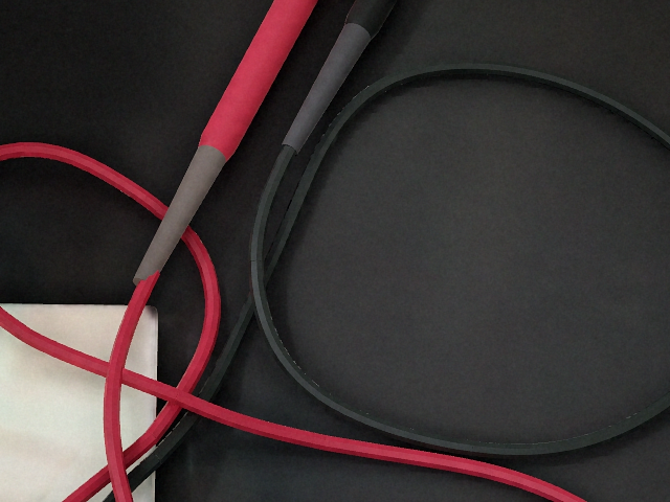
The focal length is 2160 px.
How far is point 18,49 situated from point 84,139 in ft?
0.099

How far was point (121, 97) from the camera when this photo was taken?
51.4cm

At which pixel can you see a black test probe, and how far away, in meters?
(362, 23), 0.518 meters

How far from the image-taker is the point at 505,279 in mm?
498

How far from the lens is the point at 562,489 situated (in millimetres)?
469

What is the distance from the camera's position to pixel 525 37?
53.2 cm

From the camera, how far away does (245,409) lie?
477mm

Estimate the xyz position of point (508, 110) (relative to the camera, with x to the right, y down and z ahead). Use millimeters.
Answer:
(42, -34, 521)

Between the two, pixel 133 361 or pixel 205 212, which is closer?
pixel 133 361

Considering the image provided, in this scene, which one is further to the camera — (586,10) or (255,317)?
(586,10)

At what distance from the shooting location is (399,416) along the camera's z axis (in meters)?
0.479

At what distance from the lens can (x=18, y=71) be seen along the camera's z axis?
516 mm

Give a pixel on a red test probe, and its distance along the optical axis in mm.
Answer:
[278, 18], 514 mm

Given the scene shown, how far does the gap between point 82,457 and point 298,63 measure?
12.0 cm

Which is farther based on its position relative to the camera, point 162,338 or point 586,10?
point 586,10

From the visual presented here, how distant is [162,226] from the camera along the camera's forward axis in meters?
0.483

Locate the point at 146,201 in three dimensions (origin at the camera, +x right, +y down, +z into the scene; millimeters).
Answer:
(-43, -11, 496)

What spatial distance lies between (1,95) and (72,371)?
8.1 centimetres
